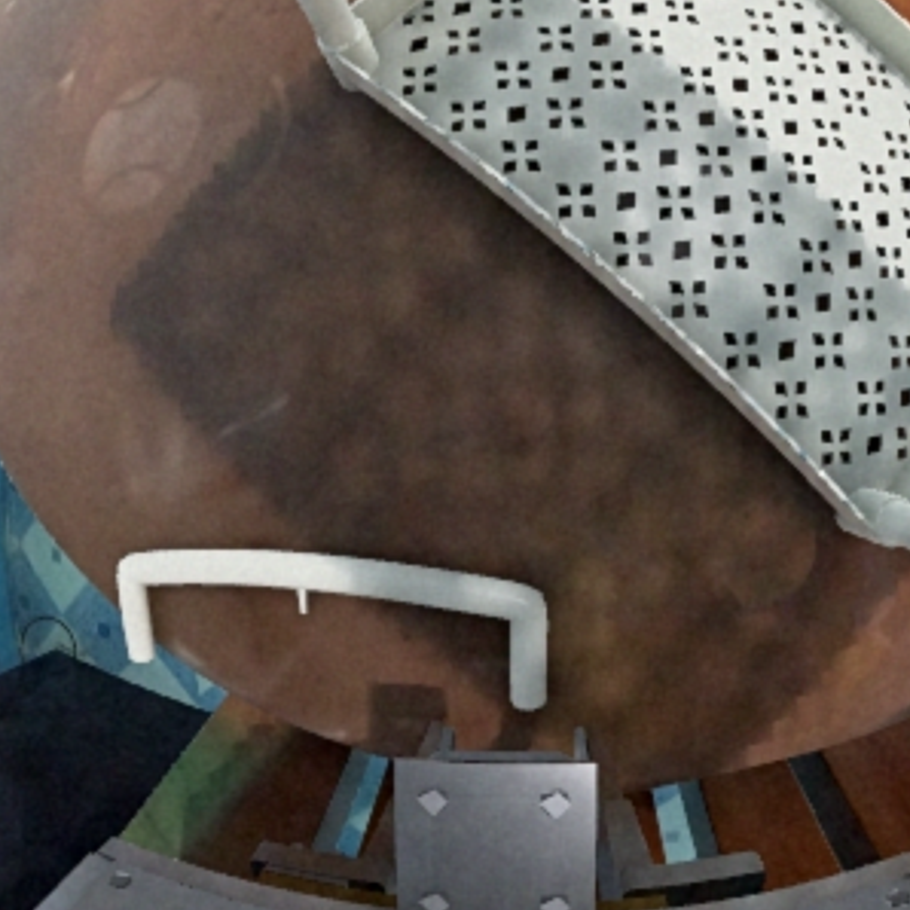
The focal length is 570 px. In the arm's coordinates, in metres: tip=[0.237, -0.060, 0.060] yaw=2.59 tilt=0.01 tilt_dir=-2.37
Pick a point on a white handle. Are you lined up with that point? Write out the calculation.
White handle: pixel (316, 572)
Going straight down, the gripper lands at: (518, 676)
Offset right in the image ≈ -0.076 m
Offset up in the image ≈ 0.040 m
Image right, in the arm's axes = (cos(yaw), sin(yaw)) = (cos(2.59), sin(2.59)) = (-0.852, 0.524)
Image up, in the arm's axes = (-sin(yaw), cos(yaw)) = (-0.524, -0.852)
Move = offset right × image right + offset up × image up = -0.076 × (-0.852, 0.524) + 0.040 × (-0.524, -0.852) = (0.044, -0.074) m
New position = tip + move = (0.237, -0.060) + (0.044, -0.074) = (0.281, -0.134) m
Distance to move = √(0.044² + (-0.074)²) = 0.086 m
Lined up (within 0.02 m)? 0.086 ≥ 0.02, so no
